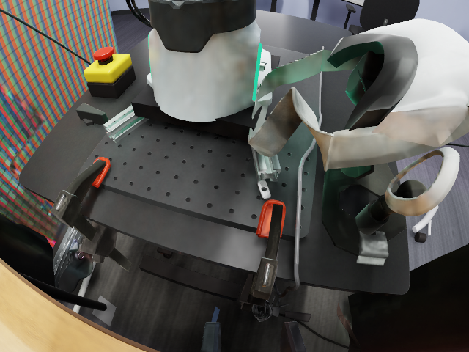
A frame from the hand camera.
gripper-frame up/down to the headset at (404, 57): Up 15cm
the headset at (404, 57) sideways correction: Right 11cm
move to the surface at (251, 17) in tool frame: Right 1cm; up 21cm; forward 17cm
